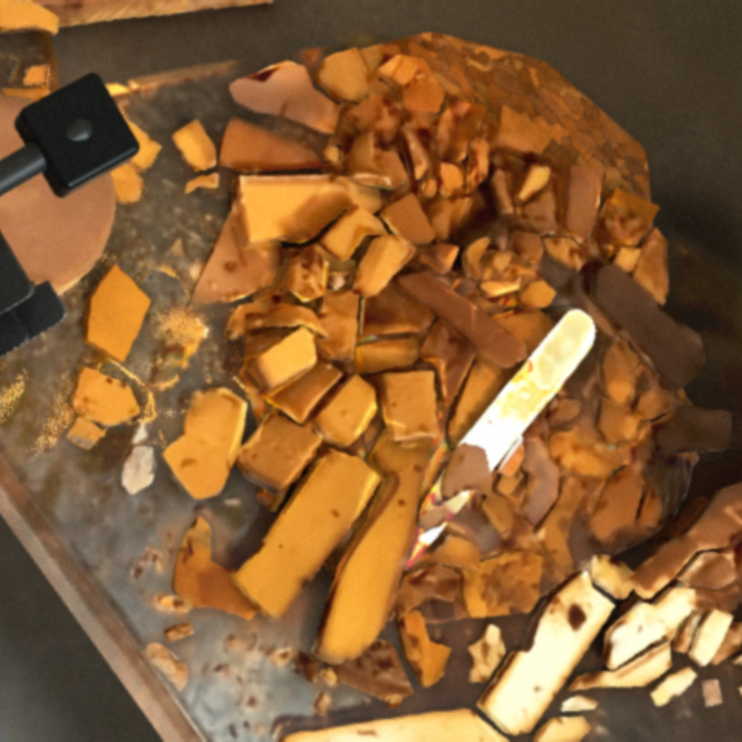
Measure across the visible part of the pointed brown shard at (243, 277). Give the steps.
Physical size: about 5.0 cm
Edges: (205, 260), (265, 287)
Size in the image = sqrt((265 - 205)^2 + (287 - 260)^2) = 66 px
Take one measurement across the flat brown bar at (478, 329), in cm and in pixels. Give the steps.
Physical size: about 10.4 cm
Edges: (409, 274), (518, 361)
Size in the image = sqrt((518 - 409)^2 + (361 - 274)^2) = 139 px
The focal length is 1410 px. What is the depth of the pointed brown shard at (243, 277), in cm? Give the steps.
Distance from the camera = focal length * physical size / size in the image = 1410 * 5.0 / 66 = 106.8 cm
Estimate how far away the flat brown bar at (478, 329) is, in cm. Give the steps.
Distance from the camera = focal length * physical size / size in the image = 1410 * 10.4 / 139 = 105.5 cm
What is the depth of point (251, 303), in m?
1.037
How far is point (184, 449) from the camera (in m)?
0.995
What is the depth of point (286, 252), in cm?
106.3
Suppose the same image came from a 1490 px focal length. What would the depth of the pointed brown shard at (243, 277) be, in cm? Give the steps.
Distance from the camera = focal length * physical size / size in the image = 1490 * 5.0 / 66 = 112.9 cm
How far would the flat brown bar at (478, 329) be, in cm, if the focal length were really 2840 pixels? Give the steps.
Distance from the camera = focal length * physical size / size in the image = 2840 * 10.4 / 139 = 212.5 cm
